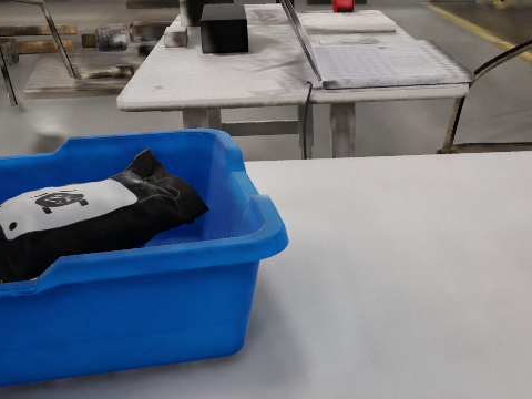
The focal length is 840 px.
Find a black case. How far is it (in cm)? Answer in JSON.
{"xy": [227, 33], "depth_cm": 176.3}
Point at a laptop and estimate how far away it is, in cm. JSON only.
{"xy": [366, 72], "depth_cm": 144.9}
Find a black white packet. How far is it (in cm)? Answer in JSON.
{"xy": [51, 213], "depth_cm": 49.5}
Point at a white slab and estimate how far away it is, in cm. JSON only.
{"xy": [356, 22], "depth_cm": 202.0}
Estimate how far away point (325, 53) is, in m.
1.642
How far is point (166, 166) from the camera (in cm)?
62.1
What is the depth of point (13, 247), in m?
0.477
